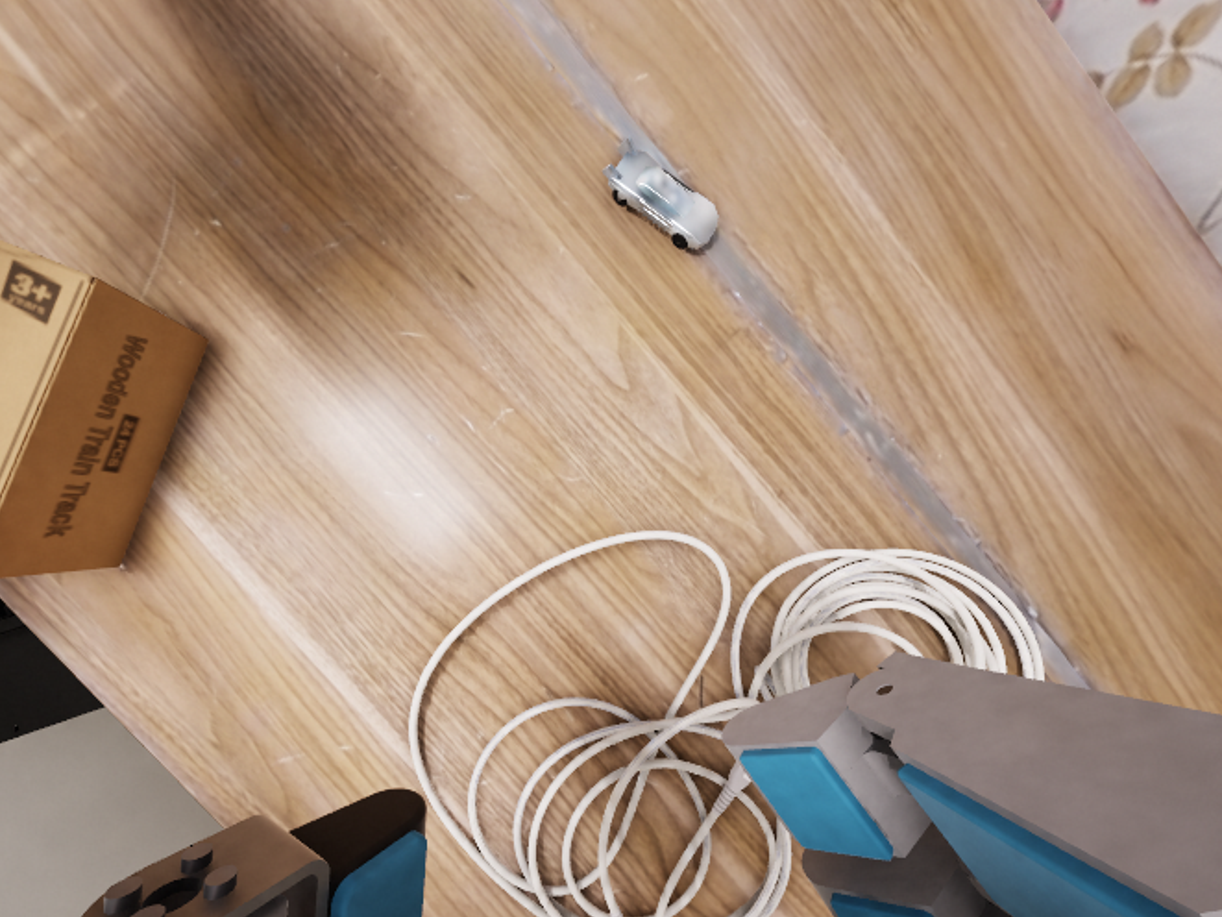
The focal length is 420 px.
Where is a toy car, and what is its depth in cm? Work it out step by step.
Pixel: (640, 182)
Opposite edges: (617, 164), (709, 240)
Apparent size = √((709 − 617)² + (240 − 164)²) = 119 px
True size ≈ 6.9 cm
Depth = focal length × true size ÷ apparent size = 420 × 6.9 ÷ 119 = 24.4 cm
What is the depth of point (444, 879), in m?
0.27
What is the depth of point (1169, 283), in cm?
28.8
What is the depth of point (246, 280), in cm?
25.1
